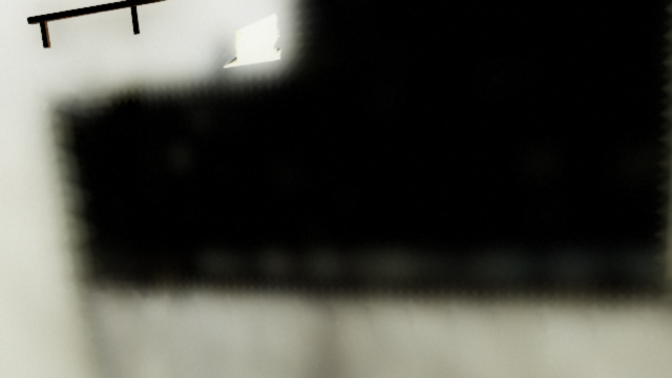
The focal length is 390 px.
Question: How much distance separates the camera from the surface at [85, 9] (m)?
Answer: 1.053

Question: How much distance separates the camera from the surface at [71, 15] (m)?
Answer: 1.065

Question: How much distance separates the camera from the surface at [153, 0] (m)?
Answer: 1.005

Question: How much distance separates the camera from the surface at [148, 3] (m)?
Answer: 1.010

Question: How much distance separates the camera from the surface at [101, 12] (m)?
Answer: 1.047

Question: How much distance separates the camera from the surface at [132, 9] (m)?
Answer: 1.024

